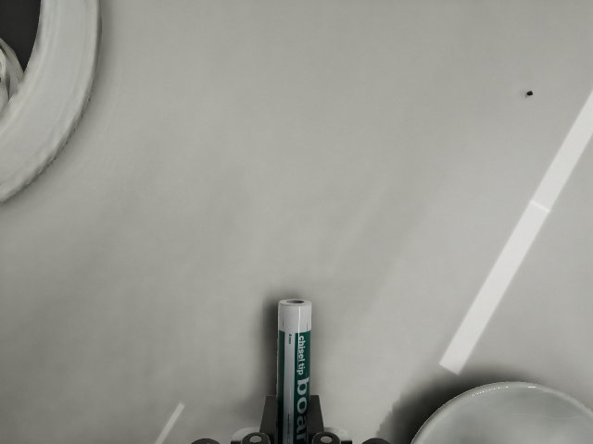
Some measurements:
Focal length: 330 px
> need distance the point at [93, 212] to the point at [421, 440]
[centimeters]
Approx. 21.6 cm
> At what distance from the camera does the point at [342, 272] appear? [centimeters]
Approx. 18.8 cm
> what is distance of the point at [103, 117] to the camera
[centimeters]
Approx. 19.3 cm
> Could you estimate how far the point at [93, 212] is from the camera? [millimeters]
Approx. 190 mm
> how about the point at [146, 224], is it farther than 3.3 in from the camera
Yep
